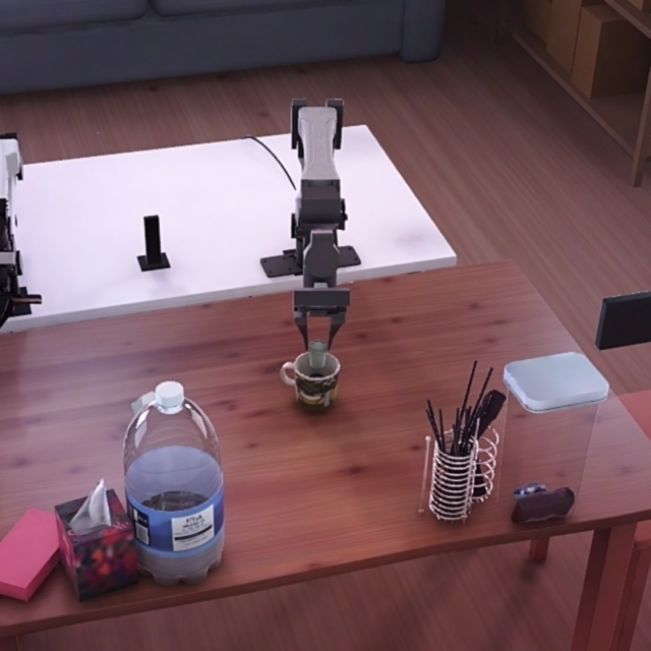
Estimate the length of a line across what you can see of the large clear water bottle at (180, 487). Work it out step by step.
Real size ≈ 14.3 cm
Opposite edges: (125, 491), (223, 484)
Size in pixels = sqrt((223 - 125)^2 + (491 - 484)^2) = 98 px
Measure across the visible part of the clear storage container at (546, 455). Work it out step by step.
Real size ≈ 13.0 cm
Opposite edges: (501, 456), (584, 470)
Size in pixels = sqrt((584 - 501)^2 + (470 - 456)^2) = 84 px
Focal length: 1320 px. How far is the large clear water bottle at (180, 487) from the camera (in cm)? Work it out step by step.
Depth = focal length * real size / size in pixels = 1320 * 14.3 / 98 = 192.6 cm
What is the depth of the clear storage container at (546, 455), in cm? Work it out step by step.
Depth = focal length * real size / size in pixels = 1320 * 13.0 / 84 = 204.3 cm
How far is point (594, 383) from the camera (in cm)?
197.4
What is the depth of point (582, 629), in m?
2.461
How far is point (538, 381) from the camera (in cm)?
197.5
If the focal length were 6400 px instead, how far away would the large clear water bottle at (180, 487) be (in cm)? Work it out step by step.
Depth = focal length * real size / size in pixels = 6400 * 14.3 / 98 = 933.9 cm
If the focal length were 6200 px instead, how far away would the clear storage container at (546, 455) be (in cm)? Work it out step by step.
Depth = focal length * real size / size in pixels = 6200 * 13.0 / 84 = 959.5 cm
